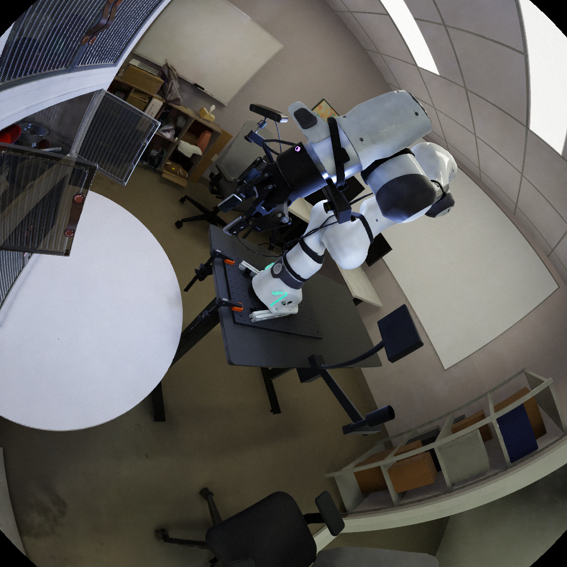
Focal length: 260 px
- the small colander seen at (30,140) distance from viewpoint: 35.3 cm
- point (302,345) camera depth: 96.7 cm
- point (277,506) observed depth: 83.4 cm
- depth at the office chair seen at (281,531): 74.2 cm
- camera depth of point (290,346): 91.3 cm
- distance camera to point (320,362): 92.9 cm
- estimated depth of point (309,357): 93.9 cm
